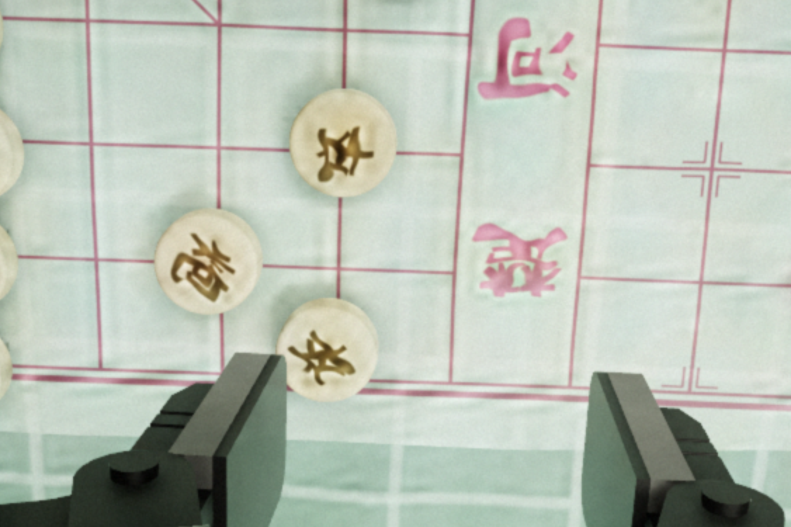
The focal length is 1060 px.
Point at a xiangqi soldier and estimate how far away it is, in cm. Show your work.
Location: (322, 146)
Opposite edges: (289, 142), (397, 142)
Span in the image = 397 − 289 = 108 px
Actual span ≈ 2.5 cm
Depth = focal length × actual span ÷ span in the image = 1060 × 2.5 ÷ 108 = 24.5 cm
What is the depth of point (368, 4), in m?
0.250
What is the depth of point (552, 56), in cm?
25.3
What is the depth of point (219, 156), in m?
0.258
